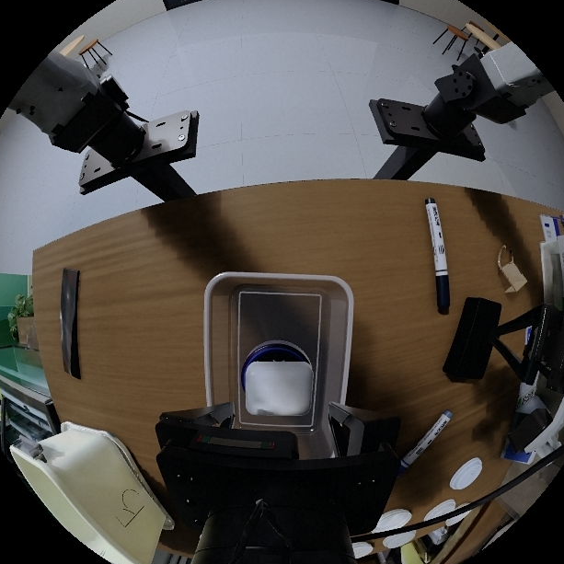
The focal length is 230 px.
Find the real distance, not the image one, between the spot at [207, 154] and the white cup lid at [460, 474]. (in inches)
73.9 in.

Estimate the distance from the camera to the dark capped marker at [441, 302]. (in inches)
9.2 in.

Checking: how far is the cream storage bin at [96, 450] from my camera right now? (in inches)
7.6 in.

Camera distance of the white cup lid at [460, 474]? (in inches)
8.8 in.

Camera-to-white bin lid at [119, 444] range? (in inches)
9.1 in.

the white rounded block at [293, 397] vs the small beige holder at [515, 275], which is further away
The small beige holder.

